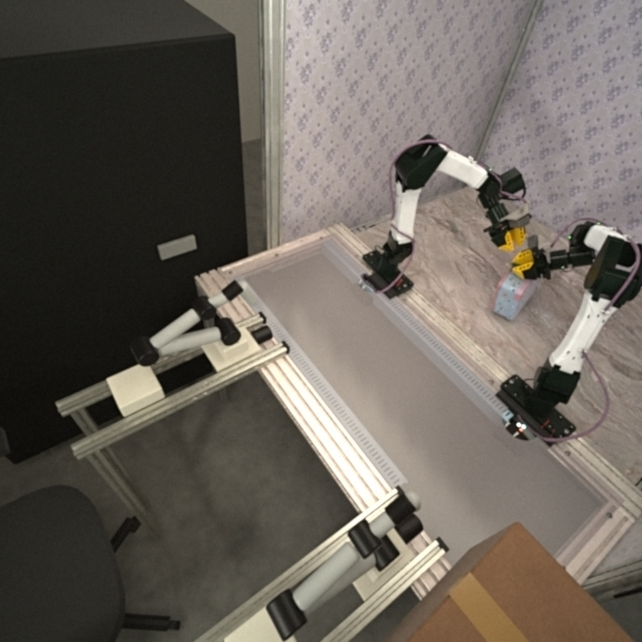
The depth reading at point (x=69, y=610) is 101.8 centimeters.
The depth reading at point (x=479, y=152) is 181.6 centimeters.
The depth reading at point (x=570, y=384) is 102.2 centimeters.
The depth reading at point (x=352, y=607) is 147.3 centimeters.
